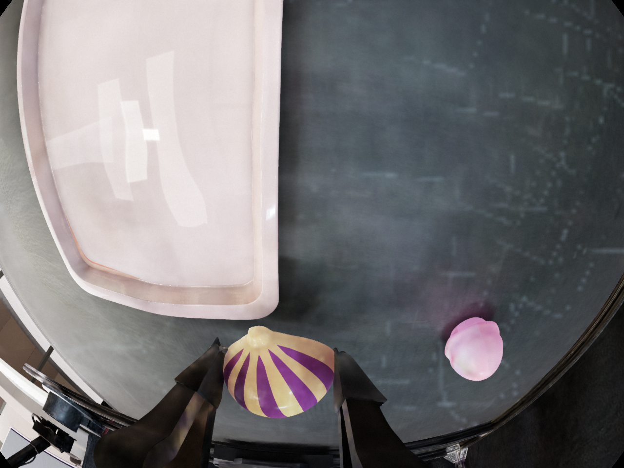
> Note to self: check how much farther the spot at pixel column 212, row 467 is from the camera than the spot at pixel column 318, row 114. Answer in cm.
Along the optical axis, the spot at pixel column 212, row 467 is offset behind the spot at pixel column 318, row 114 by 35.6 centimetres.
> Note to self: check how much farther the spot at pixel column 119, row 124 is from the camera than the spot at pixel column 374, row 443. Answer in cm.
Along the optical axis, the spot at pixel column 119, row 124 is offset behind the spot at pixel column 374, row 443 by 2.8 centimetres.
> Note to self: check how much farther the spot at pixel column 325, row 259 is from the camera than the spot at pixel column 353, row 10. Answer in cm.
Along the optical axis, the spot at pixel column 325, row 259 is offset behind the spot at pixel column 353, row 10 by 5.6 centimetres.
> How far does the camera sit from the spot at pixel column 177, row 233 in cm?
The spot at pixel column 177, row 233 lies at roughly 11.5 centimetres from the camera.
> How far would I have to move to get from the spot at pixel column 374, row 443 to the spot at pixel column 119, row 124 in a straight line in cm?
The distance from the spot at pixel column 374, row 443 to the spot at pixel column 119, row 124 is 15.4 centimetres.
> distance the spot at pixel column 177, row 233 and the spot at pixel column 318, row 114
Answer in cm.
The actual distance between the spot at pixel column 177, row 233 and the spot at pixel column 318, row 114 is close to 8.4 centimetres.
